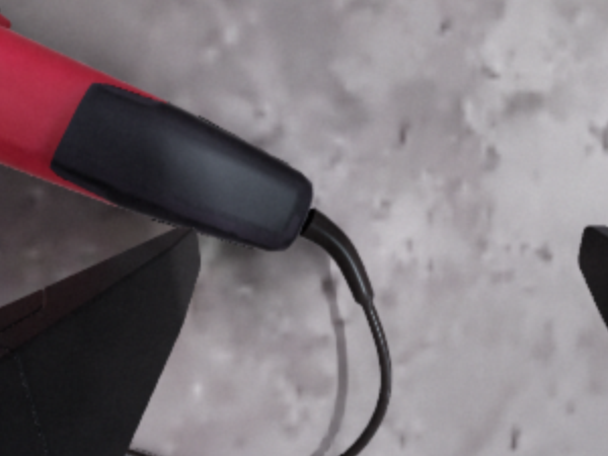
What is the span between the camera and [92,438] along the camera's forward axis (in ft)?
0.264

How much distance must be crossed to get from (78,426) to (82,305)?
0.017m

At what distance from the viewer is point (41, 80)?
0.190 metres

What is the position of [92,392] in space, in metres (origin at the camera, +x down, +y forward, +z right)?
(0.023, 0.079, -0.030)

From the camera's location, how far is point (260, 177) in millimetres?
210

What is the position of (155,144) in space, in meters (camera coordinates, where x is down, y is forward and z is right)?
(-0.037, 0.200, -0.058)

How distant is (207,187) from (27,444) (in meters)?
0.146

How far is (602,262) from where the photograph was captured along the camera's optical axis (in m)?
0.094

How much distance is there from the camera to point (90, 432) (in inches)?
3.14

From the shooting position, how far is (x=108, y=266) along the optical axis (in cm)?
8.9

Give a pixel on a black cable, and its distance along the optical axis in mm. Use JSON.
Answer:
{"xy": [351, 272], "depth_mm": 227}

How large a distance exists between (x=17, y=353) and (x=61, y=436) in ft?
0.054

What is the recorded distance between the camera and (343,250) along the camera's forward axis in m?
0.226

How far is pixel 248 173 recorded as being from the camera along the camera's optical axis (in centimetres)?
20.9
